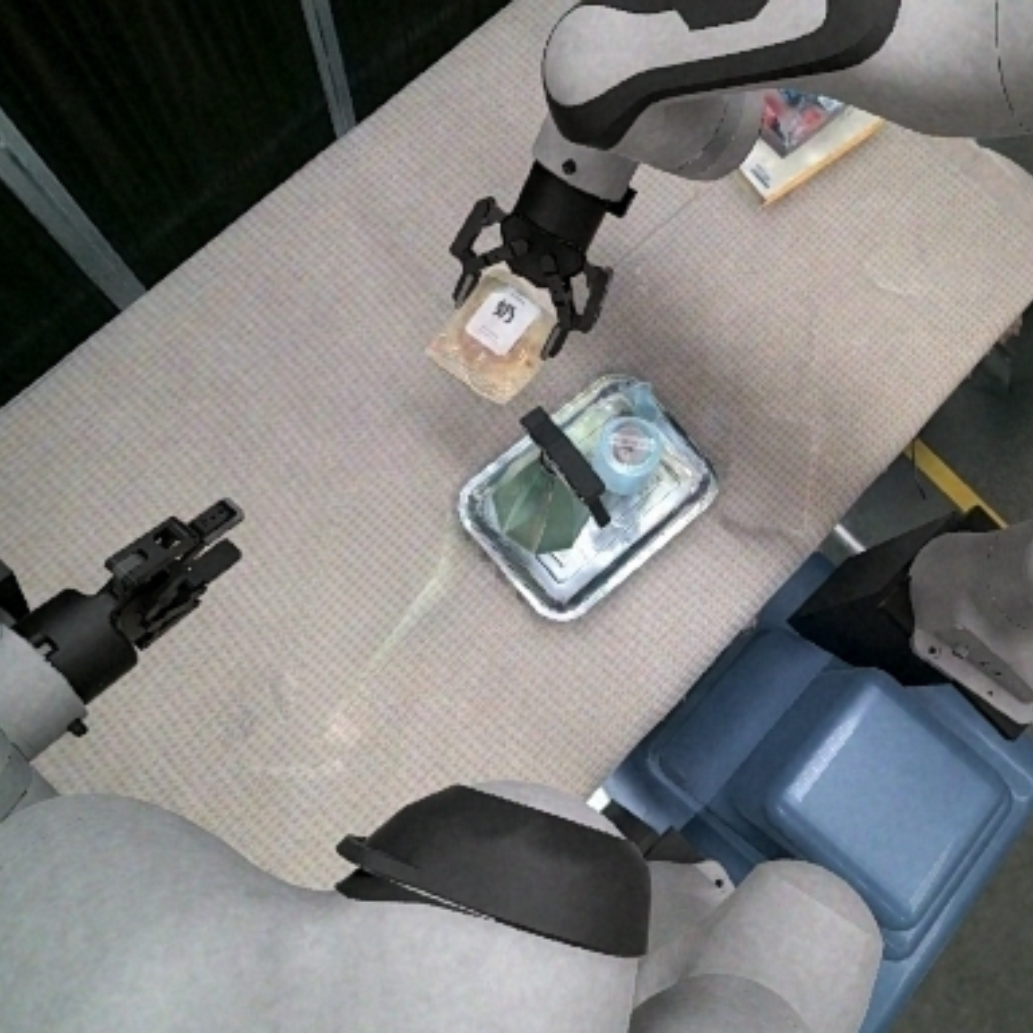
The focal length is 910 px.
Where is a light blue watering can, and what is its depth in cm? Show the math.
Location: (628, 455)
Edge pixels: (615, 492), (650, 384)
Span in the image = √((650 - 615)² + (492 - 384)²) = 114 px
Real span ≈ 12.1 cm
Depth = focal length × real span / span in the image = 910 × 12.1 / 114 = 96.6 cm
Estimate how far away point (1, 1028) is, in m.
0.281
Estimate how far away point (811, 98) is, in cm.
109.2
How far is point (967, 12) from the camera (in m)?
0.491
